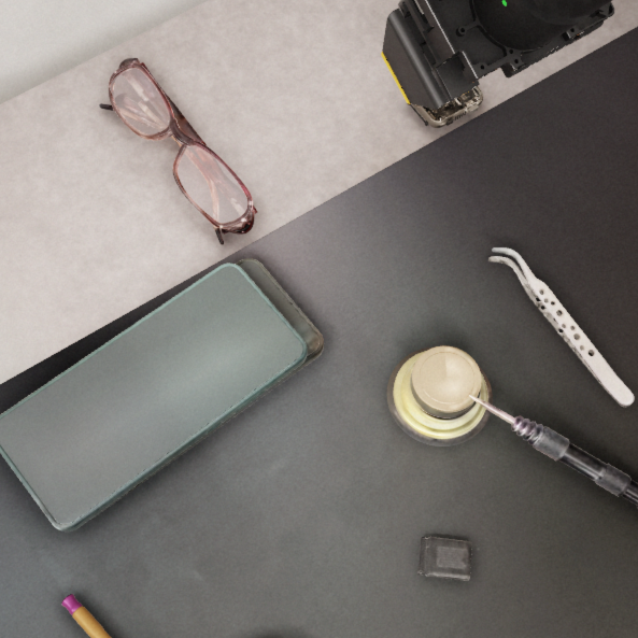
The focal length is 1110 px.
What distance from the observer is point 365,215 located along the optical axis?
711 millimetres

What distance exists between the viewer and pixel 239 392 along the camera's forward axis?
638 millimetres

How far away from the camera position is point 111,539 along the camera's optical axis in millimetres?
618

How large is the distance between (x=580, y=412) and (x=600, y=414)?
0.01 metres

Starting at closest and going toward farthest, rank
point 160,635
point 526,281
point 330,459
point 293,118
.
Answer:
point 160,635, point 330,459, point 526,281, point 293,118

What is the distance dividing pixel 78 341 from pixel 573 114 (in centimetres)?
36.0

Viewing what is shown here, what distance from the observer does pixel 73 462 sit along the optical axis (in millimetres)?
617

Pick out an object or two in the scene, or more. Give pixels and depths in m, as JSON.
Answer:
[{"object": "black screwdriver", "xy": [629, 492], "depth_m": 0.624}, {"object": "red framed eyeglasses", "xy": [198, 187], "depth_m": 0.694}, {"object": "white tweezers", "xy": [610, 383], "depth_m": 0.666}, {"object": "round stepped container", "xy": [447, 420], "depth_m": 0.636}, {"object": "small dark grey battery", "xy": [456, 561], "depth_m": 0.617}, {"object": "green rectangular slab", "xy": [171, 396], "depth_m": 0.635}]

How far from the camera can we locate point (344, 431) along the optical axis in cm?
65.0

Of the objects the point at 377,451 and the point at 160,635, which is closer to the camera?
the point at 160,635

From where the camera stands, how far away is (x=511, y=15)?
0.58 metres

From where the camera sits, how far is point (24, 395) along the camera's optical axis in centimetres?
65.1

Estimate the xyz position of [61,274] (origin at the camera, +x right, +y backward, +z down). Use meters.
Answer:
(-0.158, -0.688, -0.027)

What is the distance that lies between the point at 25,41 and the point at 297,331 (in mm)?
297

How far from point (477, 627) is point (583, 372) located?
6.62 inches

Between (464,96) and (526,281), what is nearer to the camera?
(526,281)

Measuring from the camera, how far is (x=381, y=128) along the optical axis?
743 millimetres

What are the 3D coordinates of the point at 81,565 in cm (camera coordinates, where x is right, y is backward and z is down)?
(-13.0, -61.1, 13.5)
